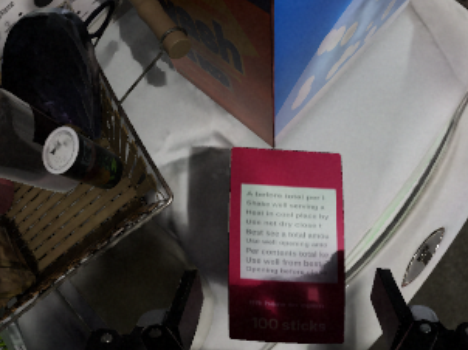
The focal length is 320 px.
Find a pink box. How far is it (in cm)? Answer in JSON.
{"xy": [310, 277], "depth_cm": 17.1}
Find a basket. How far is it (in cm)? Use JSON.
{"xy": [174, 45], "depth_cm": 19.8}
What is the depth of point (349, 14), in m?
0.225
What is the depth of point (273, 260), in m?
0.173
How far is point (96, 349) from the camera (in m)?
0.087
